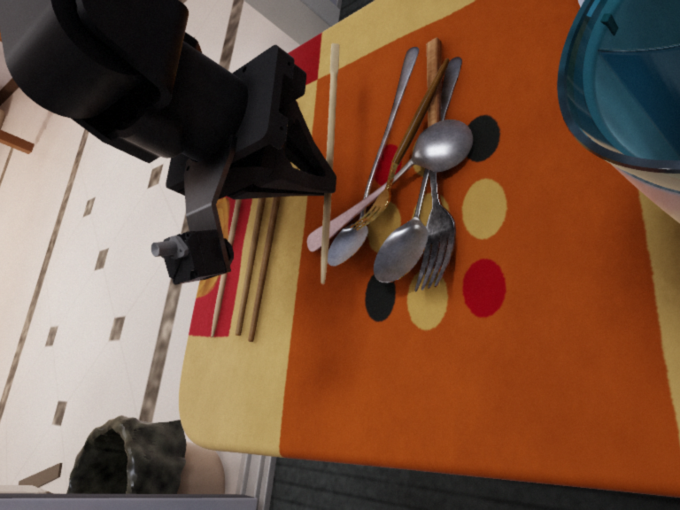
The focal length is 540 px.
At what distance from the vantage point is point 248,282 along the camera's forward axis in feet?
1.659

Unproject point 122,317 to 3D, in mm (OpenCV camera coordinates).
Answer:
(-755, 217, 1903)

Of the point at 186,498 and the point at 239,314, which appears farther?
the point at 186,498

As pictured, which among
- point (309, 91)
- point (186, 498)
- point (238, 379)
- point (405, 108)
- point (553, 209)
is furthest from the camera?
point (186, 498)

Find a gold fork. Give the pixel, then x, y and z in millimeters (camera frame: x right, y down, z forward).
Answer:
(386,194), at (35, -45, 403)

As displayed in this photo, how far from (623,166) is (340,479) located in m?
0.998

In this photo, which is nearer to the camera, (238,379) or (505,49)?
(505,49)

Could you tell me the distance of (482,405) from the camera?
31.1 centimetres

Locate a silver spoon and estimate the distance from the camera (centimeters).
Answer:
(399, 251), 38.3 centimeters

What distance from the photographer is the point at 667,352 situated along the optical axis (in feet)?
0.835

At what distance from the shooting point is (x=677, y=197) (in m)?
0.169

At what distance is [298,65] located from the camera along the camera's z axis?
57.4 cm

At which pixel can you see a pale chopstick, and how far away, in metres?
(329, 160), 0.405 metres

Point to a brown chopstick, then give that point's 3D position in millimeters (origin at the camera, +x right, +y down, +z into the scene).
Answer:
(254, 234), at (-82, -20, 520)

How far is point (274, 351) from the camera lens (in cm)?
45.4

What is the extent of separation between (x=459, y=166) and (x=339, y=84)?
0.186 metres

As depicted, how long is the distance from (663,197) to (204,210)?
0.224m

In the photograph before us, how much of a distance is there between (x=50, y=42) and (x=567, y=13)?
0.310 metres

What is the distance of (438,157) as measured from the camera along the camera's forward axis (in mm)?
376

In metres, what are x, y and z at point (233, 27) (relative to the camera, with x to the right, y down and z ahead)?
(-0.400, -0.857, 2.042)

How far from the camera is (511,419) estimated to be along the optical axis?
29.7 cm
